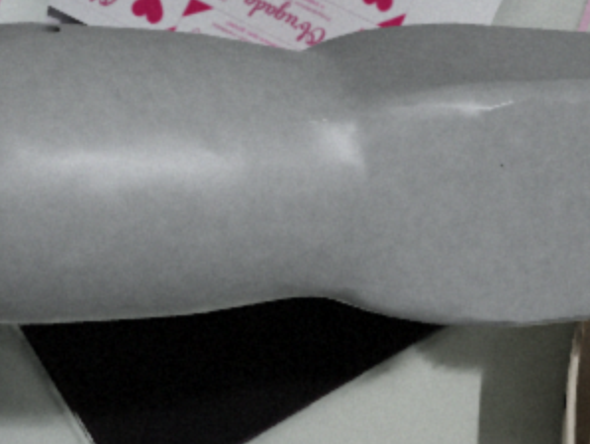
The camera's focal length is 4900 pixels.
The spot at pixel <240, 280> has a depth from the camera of 6 ft.
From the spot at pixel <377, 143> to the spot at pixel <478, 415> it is 1 ft.
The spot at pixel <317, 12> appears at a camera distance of 7 ft.
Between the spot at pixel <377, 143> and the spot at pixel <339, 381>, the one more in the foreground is the spot at pixel <377, 143>.
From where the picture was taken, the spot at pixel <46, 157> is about 5 ft away.
